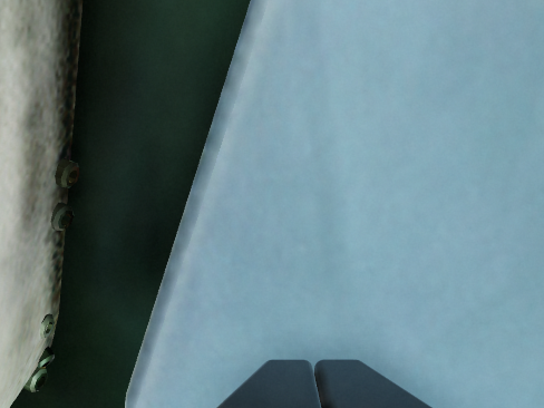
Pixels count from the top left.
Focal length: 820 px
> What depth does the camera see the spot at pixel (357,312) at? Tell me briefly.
That's 82 mm.
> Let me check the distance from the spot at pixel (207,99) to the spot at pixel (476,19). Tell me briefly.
It comes to 51 mm.
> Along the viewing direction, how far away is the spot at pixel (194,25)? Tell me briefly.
110 mm, roughly.
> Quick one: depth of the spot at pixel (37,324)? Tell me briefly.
The spot at pixel (37,324) sits about 124 mm away.
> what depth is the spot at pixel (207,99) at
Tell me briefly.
Roughly 113 mm.
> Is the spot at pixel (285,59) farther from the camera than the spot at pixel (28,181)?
No.
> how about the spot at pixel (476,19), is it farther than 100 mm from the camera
No.
